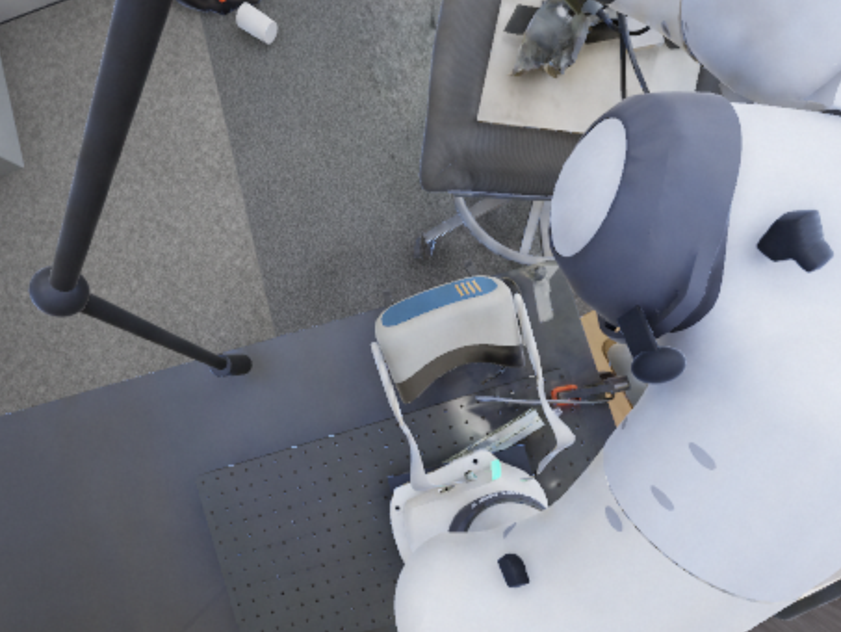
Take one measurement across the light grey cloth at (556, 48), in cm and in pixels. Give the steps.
Physical size ~ 8.5 cm
Edge pixels: (526, 29), (575, 61)
Size in pixels = sqrt((575 - 526)**2 + (61 - 29)**2) = 59 px
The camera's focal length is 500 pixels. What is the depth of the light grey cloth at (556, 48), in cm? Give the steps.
Depth = focal length * physical size / size in pixels = 500 * 8.5 / 59 = 72.0 cm
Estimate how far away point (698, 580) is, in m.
0.235
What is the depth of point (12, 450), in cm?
86.8
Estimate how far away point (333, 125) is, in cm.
158.5
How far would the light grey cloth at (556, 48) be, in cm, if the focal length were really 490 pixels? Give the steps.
Depth = focal length * physical size / size in pixels = 490 * 8.5 / 59 = 70.6 cm
